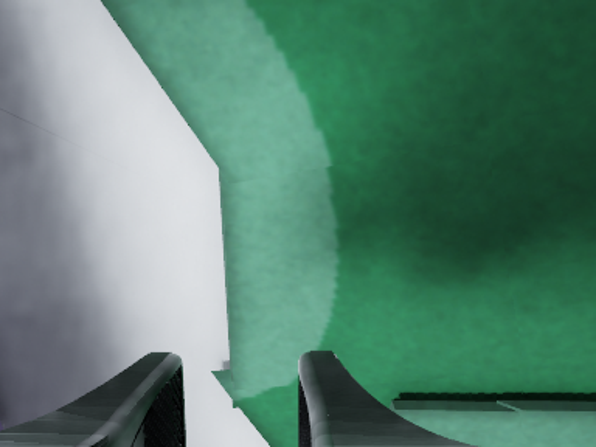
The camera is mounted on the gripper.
**Question:** At what distance from the camera does pixel <264, 179> appear (mm)?
**Answer:** ~172 mm

**Question:** At what distance from the camera does pixel <44, 286> appear (mm)?
**Answer:** ~206 mm

**Question:** At what distance from the camera does pixel <581, 17> appear (mm)?
**Answer:** ~143 mm

**Question:** At what distance from the camera does pixel <590, 430> appear (mm)?
**Answer:** ~189 mm

